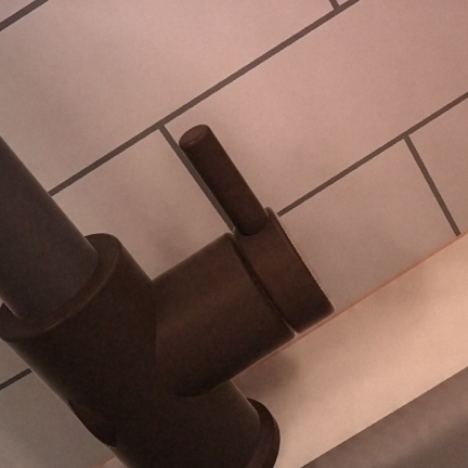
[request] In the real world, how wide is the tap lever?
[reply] 11 mm
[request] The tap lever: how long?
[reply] 51 mm
